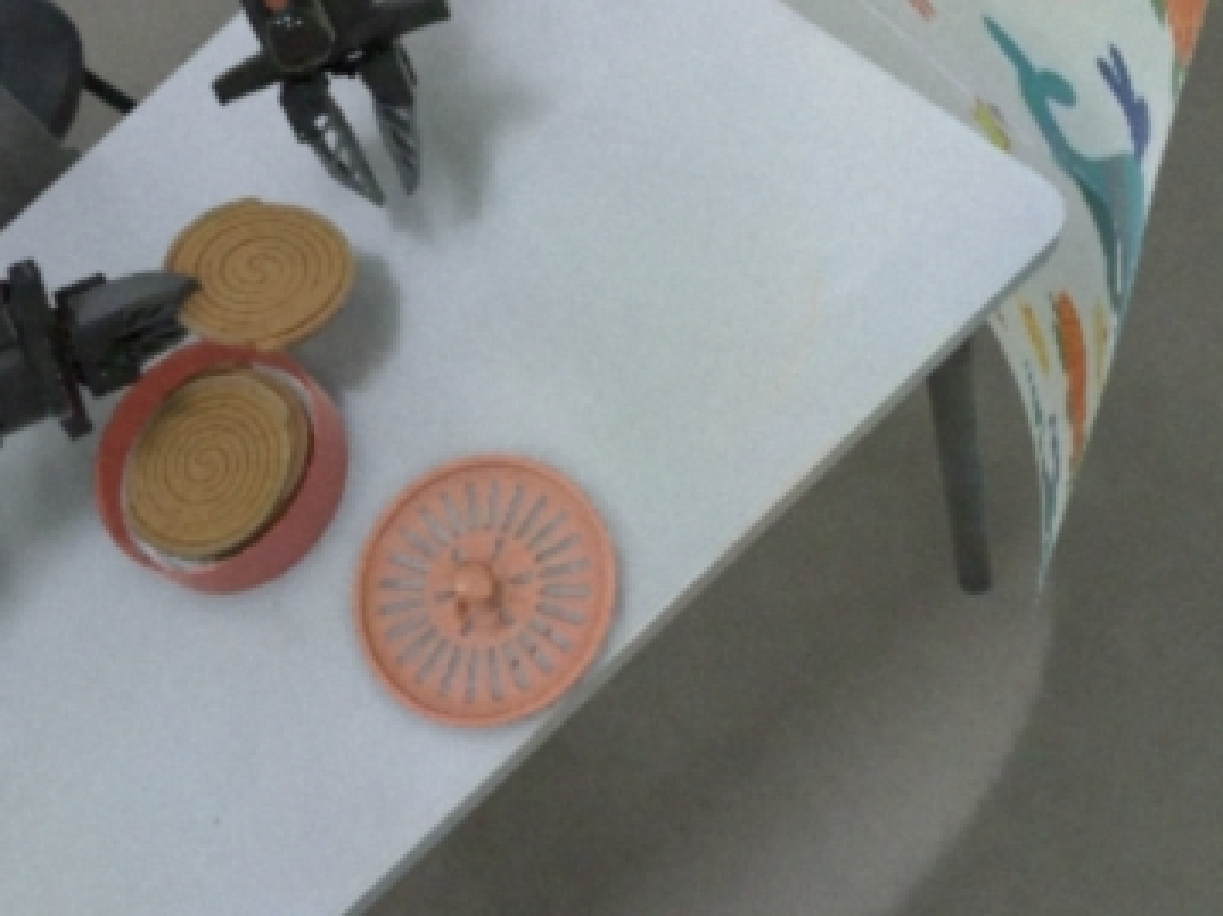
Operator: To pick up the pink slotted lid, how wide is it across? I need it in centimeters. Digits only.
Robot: 16.1
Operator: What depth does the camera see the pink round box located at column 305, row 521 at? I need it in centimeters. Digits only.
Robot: 91.1
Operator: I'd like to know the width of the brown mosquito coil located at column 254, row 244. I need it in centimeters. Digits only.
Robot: 11.8
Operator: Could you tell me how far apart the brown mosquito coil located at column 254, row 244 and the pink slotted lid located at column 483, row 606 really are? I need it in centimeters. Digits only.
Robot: 26.2
